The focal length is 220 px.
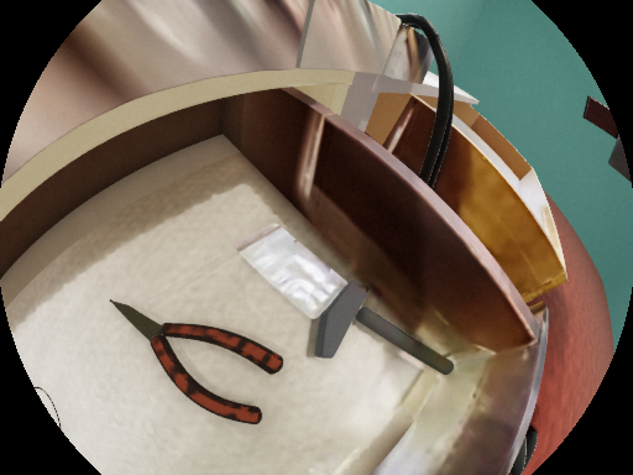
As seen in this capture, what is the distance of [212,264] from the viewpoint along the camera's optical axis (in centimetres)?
16.3

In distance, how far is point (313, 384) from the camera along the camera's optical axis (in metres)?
0.136

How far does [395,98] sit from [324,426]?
32.8 cm

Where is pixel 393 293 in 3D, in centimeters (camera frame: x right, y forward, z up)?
(6.6, 17.6, -4.8)

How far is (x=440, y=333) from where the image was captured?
0.509ft

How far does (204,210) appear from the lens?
0.186 meters

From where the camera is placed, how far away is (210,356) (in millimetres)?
127

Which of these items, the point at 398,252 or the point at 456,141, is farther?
the point at 456,141

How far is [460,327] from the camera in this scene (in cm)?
13.6

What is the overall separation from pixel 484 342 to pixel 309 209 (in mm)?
190

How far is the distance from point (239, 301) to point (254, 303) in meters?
0.012

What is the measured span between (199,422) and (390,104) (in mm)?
356

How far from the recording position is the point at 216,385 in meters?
0.117

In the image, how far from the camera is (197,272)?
156 millimetres

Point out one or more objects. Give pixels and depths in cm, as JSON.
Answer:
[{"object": "plastic bag", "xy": [304, 291], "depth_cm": 17.0}, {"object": "red handled pliers", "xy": [197, 330], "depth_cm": 12.2}, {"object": "black hose", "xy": [429, 160], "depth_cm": 17.7}, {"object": "dark grey hammer", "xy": [351, 296], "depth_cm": 15.9}]

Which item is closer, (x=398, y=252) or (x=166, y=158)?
(x=398, y=252)

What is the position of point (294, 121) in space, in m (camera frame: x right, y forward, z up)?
(-0.017, 0.155, 0.090)

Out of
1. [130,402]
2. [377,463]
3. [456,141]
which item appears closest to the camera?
[130,402]
